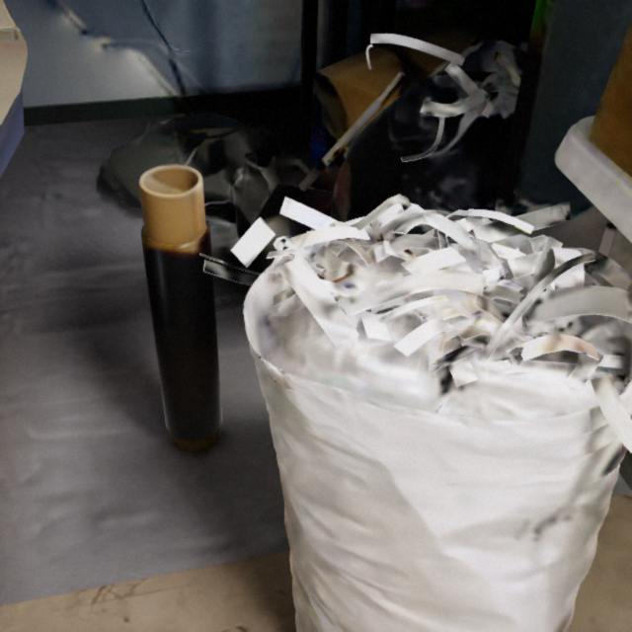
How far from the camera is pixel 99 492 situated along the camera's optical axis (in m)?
1.399

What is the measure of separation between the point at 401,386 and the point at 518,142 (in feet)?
1.743

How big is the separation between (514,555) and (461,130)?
773mm

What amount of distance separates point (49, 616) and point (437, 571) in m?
0.680

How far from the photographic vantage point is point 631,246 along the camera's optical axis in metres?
0.917

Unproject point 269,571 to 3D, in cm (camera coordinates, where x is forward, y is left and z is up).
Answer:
(128.8, 7.5, -41.0)

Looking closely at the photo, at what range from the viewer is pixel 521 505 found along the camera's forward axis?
2.573 feet

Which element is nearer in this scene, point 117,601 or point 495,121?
point 117,601

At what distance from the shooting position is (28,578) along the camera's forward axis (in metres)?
1.266

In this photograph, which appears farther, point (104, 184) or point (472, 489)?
point (104, 184)

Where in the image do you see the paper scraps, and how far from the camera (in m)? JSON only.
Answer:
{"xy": [405, 284], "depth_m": 0.774}

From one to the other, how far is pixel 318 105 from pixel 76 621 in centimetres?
135.4

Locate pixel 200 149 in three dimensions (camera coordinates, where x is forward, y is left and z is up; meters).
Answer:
(2.105, 0.302, 0.436)

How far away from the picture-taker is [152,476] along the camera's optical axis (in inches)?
56.25

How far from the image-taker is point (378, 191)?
1.415 m

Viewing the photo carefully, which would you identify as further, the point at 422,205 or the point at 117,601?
the point at 422,205

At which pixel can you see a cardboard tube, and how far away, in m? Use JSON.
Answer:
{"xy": [197, 350], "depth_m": 1.310}

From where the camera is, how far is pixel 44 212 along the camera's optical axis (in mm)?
2079

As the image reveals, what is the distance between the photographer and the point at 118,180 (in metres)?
2.030

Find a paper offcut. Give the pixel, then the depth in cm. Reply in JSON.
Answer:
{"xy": [554, 341], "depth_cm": 73.2}
